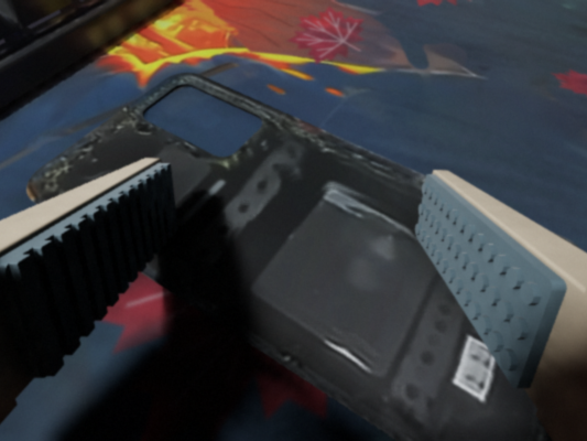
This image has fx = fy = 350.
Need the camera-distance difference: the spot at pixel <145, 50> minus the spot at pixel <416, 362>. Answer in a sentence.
The spot at pixel <145, 50> is farther by 7.3 cm.
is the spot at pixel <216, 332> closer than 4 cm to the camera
No.
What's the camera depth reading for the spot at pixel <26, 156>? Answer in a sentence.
I'd estimate 12.2 cm.
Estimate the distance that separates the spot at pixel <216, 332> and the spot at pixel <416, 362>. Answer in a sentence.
I get 5.0 cm.
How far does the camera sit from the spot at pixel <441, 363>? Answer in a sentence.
The spot at pixel <441, 363> sits about 8.3 cm away.
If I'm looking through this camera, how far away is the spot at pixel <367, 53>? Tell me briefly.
Looks like 15.6 cm.
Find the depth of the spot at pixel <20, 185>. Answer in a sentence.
I'd estimate 11.6 cm.
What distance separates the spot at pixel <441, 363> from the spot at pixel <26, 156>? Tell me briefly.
14.1 cm
